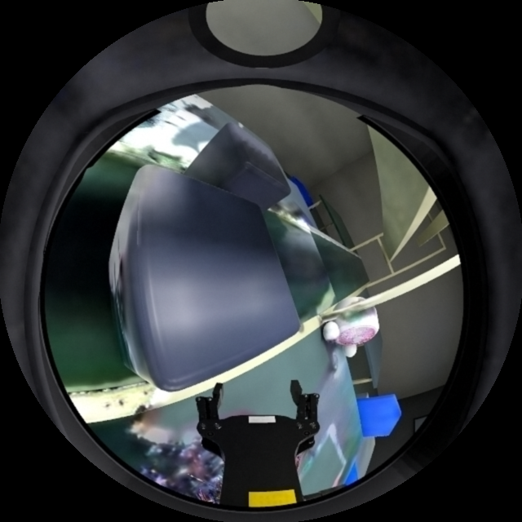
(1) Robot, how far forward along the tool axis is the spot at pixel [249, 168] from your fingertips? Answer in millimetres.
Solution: 99
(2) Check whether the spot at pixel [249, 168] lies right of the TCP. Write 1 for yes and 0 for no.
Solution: 0
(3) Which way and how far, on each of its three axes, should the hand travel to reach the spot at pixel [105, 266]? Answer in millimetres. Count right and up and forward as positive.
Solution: (-224, 127, 46)
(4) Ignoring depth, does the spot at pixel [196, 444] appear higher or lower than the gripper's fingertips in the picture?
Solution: lower
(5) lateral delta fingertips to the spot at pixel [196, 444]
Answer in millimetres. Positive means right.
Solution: -96
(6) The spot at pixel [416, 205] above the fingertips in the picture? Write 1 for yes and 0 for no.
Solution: 1
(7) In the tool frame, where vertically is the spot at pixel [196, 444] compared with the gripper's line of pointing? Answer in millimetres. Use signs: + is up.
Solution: -150
